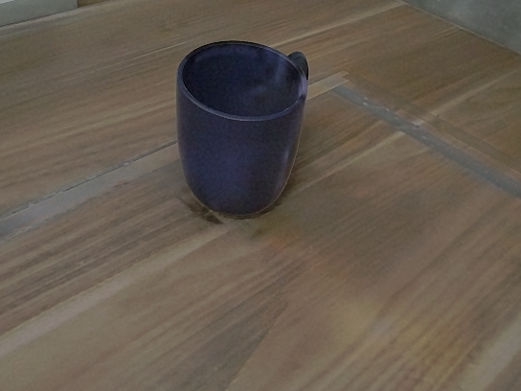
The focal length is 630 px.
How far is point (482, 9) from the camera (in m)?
0.698
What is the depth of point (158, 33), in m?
0.622
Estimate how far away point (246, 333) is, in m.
0.346
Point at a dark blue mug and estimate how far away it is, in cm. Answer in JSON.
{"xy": [228, 172], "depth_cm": 38.7}
